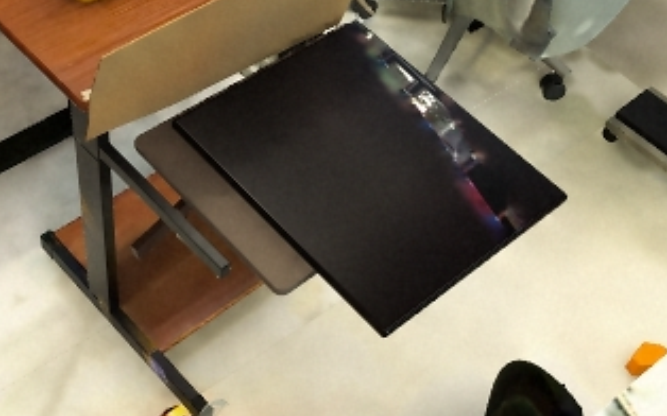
Input: Give the depth of pixel 26,153 relative to the camera.
Output: 2.52 meters
Input: Find which of pixel 194,71 and pixel 43,126 lies farther from the camera.
Output: pixel 43,126
Input: Give me the depth of pixel 527,35.
Output: 2.35 meters
Input: What's the distance to pixel 158,211 from the camera position?
Output: 1.79 meters
Input: How far into the scene is pixel 536,15, counting from the camera?
Output: 2.32 meters
Input: Pixel 149,347 is how far from the camera?
Output: 2.22 meters
